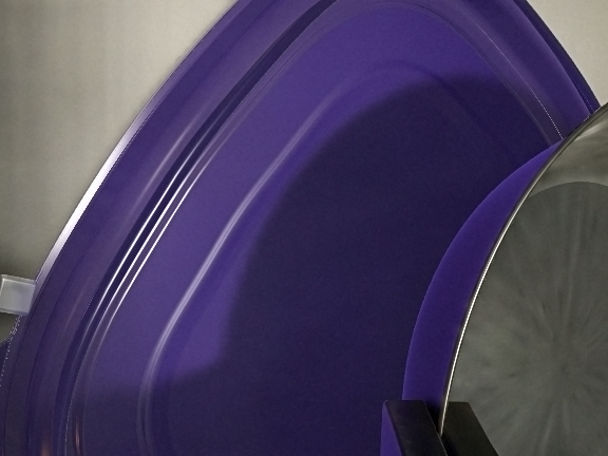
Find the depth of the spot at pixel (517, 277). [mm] about 201 mm
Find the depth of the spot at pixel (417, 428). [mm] about 154 mm
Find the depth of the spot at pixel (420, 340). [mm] about 176 mm
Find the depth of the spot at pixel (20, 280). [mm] about 163 mm
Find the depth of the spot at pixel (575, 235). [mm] about 211 mm
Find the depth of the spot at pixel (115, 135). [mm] about 174 mm
